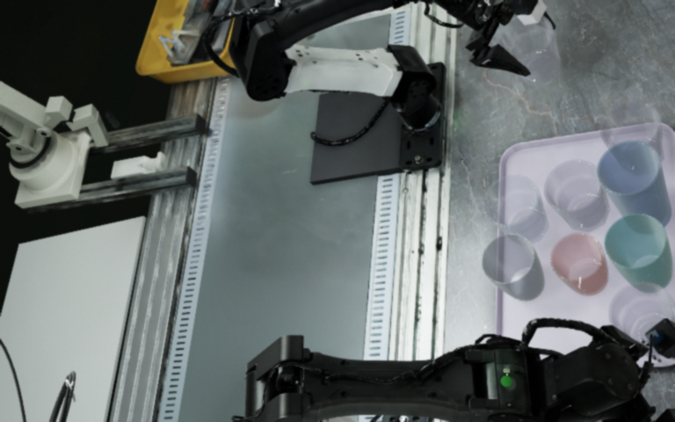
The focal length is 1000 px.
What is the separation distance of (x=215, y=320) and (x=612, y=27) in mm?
818

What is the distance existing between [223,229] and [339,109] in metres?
0.299

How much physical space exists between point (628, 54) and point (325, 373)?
2.741 feet

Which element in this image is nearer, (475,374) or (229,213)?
(475,374)

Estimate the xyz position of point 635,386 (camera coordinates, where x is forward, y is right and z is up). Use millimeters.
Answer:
(1026, 307, -181)

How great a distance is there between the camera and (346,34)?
6.125ft

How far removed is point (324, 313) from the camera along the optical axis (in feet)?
5.272

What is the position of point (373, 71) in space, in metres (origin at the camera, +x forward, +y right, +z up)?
(1.521, 0.056, 0.213)

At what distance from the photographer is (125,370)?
1.755 meters

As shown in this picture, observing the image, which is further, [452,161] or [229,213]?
[229,213]

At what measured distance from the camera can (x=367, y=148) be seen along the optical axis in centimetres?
170.5

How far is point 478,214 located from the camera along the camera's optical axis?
1573 millimetres

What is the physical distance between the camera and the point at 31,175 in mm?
1930

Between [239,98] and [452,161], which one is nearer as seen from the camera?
[452,161]

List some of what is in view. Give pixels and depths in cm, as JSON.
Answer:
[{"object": "pink glass", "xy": [587, 273], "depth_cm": 143.0}, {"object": "blue glass", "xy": [623, 163], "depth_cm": 138.7}, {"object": "frosted clear glass", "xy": [516, 265], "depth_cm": 147.8}, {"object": "teal glass", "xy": [649, 249], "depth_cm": 139.4}]

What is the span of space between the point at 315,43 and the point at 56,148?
54.2cm

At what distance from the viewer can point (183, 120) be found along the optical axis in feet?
6.317

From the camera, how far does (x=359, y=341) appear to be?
1554mm
